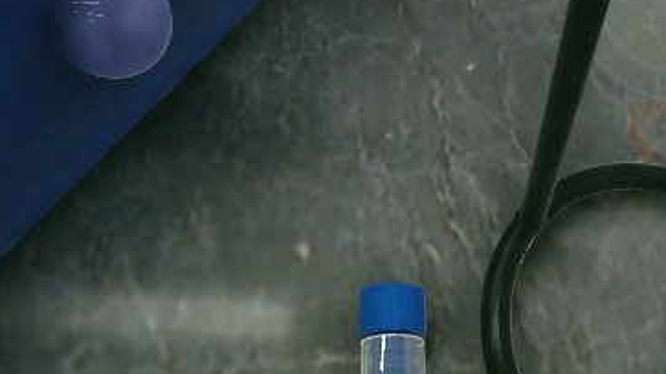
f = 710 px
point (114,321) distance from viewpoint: 5.4 inches
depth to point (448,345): 5.5 inches
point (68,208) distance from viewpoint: 5.8 inches
